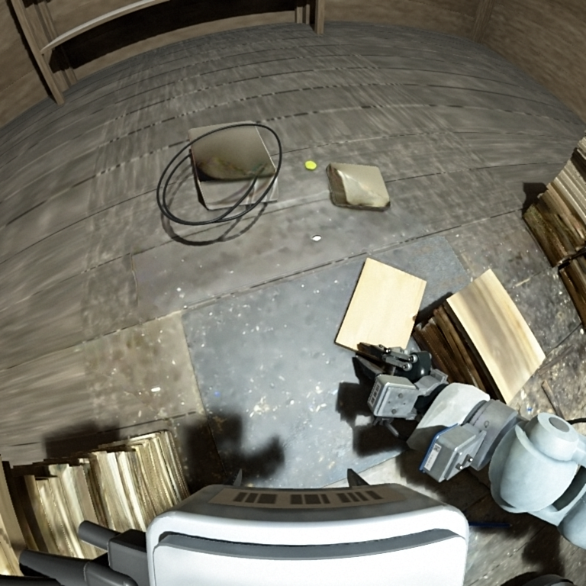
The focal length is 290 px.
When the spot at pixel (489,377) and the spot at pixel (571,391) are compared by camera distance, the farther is the spot at pixel (571,391).
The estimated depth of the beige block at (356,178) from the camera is 623 mm.
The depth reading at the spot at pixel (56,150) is 798 mm.
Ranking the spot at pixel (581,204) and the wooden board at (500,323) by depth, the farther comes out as the spot at pixel (581,204).
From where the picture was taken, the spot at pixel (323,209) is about 620 mm away.
